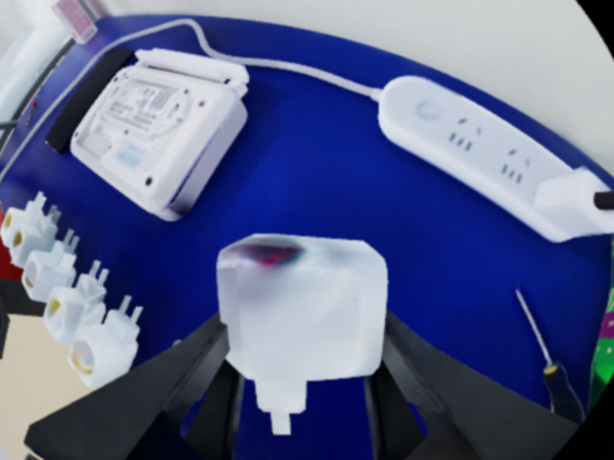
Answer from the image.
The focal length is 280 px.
Of the white power strip at (422,133) and the white router at (185,199), which is a longer way from the camera?
The white router
Between the white router at (185,199) and the white power strip at (422,133), how far is it? Answer in inches. Roughly is fine.
7 in
distance camera the surface at (612,313)
Answer in inches. Roughly is fine.
5 in
Going by depth from the camera, is the white charger plug at (563,200) the nearer one relative to the surface at (524,161)?
Yes
the depth at the surface at (122,358)? Answer in inches. Roughly is fine.
7 in
Distance, the white charger plug at (563,200) to the surface at (612,313)? Answer in inches. Roughly is fine.
5 in
